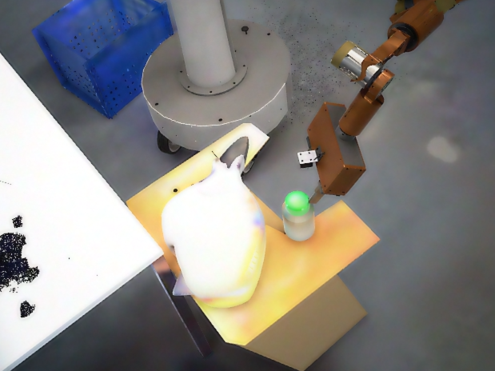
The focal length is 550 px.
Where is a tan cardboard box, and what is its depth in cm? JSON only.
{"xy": [297, 285], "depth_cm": 116.7}
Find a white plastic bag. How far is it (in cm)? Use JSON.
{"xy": [210, 253], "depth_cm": 109.7}
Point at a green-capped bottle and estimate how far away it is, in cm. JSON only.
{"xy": [301, 229], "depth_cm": 118.4}
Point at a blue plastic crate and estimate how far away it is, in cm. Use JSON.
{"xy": [107, 72], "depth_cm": 223.8}
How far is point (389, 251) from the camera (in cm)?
177.5
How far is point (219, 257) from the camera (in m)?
1.09
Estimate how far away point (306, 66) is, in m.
2.36
